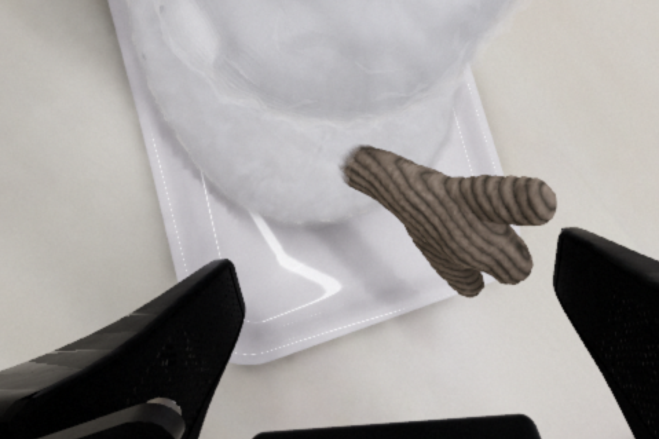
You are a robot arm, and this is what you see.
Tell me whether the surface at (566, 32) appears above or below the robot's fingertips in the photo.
Above.
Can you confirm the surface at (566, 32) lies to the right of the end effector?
Yes.
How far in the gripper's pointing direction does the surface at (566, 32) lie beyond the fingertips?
Roughly 9.3 in.
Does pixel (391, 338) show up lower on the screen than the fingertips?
Yes.
